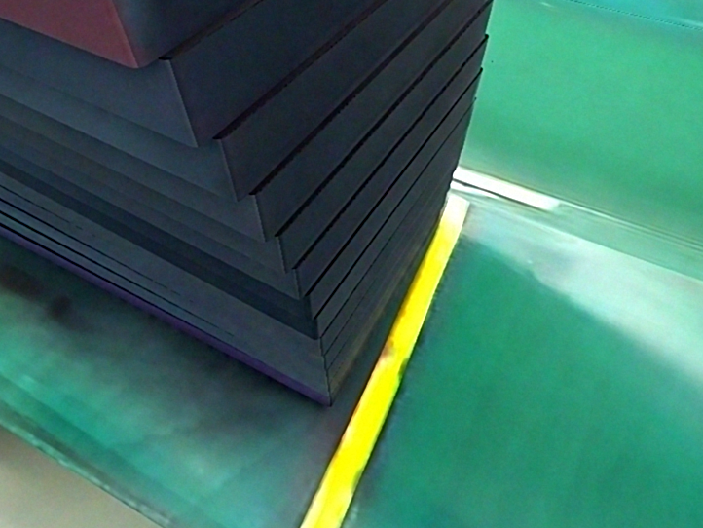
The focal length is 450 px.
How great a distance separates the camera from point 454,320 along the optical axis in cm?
35.1

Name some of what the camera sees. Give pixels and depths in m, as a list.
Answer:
- dark grey slab (247, 324): 0.262 m

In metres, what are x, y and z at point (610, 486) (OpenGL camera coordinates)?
(0.167, -0.144, -0.276)

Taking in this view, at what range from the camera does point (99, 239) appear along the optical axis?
28.7cm

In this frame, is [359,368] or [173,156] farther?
[359,368]

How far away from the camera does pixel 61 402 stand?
306 mm

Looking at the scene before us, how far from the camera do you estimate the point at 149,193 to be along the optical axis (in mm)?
176

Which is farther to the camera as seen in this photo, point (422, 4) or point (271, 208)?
point (422, 4)

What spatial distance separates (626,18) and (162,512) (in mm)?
822

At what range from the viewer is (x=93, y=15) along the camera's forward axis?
84 mm

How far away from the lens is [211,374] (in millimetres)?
320

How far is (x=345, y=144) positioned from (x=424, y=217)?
0.545 ft

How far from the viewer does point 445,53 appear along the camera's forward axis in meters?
0.221

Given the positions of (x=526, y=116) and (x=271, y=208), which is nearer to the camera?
(x=271, y=208)

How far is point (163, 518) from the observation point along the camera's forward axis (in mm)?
262

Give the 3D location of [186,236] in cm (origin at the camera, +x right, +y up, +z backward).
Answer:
(-7.2, 1.2, -19.7)

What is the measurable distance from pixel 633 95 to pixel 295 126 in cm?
56.3

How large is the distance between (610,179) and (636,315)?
0.163 metres
